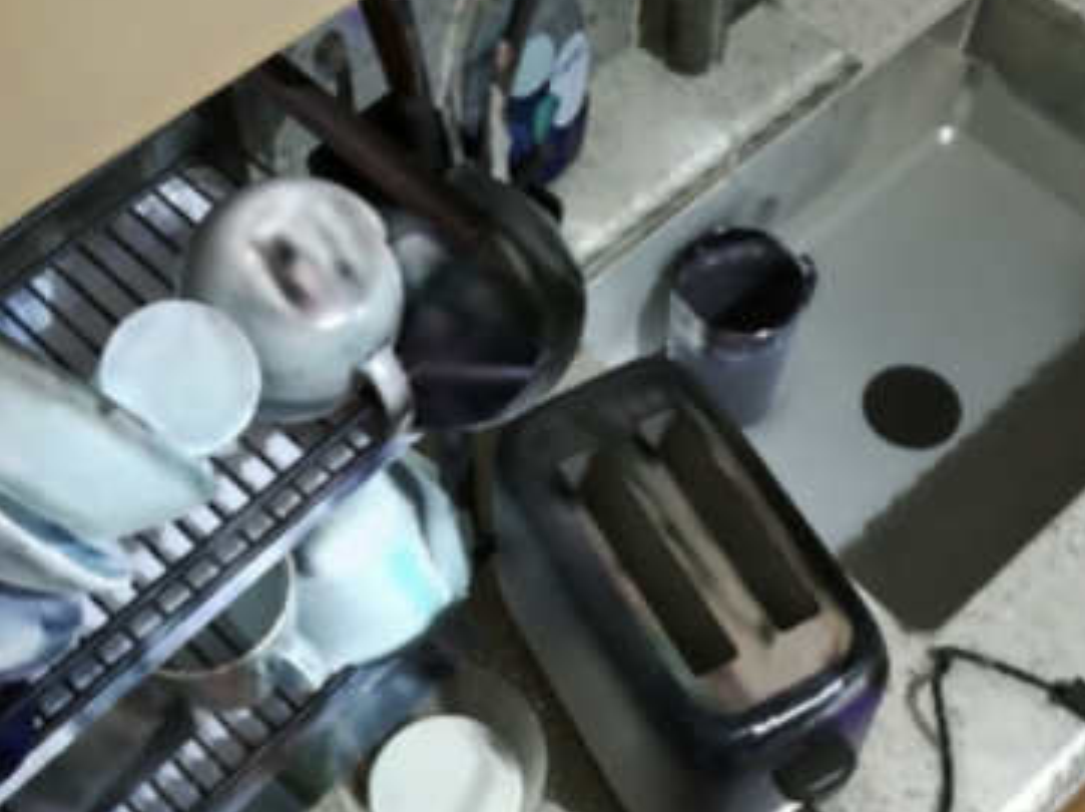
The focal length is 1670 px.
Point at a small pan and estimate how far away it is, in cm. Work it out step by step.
Location: (524, 293)
Edge pixels: (402, 312), (582, 275)
Span in pixels = √((582 - 402)² + (312 - 275)²) = 184 px
Actual span ≈ 9.3 cm
Distance from the camera = focal length · actual span / span in pixels = 1670 · 9.3 / 184 = 84.4 cm
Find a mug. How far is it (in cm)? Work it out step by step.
Location: (758, 308)
Edge pixels: (670, 302), (793, 344)
Span in pixels = √((793 - 670)² + (344 - 302)²) = 130 px
Actual span ≈ 10.4 cm
Distance from the camera = focal length · actual span / span in pixels = 1670 · 10.4 / 130 = 133.6 cm
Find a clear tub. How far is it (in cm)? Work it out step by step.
Location: (455, 789)
Edge pixels: (327, 765), (555, 765)
Span in pixels = 555 - 327 = 228 px
Actual span ≈ 13.3 cm
Distance from the camera = focal length · actual span / span in pixels = 1670 · 13.3 / 228 = 97.4 cm
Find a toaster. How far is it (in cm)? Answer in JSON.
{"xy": [662, 587], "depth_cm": 95.6}
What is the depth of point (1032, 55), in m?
1.461
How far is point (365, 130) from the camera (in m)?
0.805
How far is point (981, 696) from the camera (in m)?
1.060
